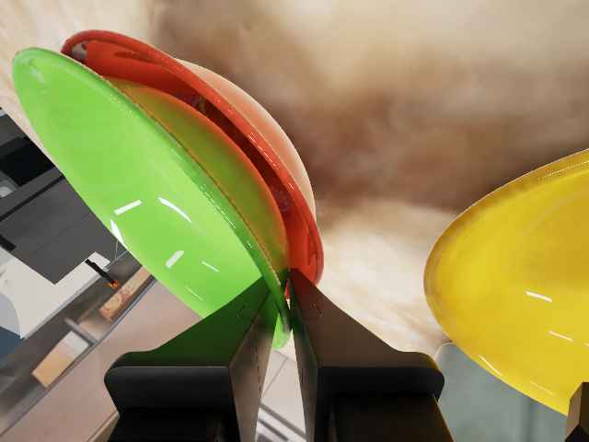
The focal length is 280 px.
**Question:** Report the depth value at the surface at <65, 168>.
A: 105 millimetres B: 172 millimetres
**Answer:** B

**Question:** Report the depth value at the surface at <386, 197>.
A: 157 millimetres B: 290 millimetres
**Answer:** A

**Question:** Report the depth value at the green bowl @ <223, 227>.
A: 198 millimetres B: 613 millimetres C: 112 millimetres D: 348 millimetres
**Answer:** A

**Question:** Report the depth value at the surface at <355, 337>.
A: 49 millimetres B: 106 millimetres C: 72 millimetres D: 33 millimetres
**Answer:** C

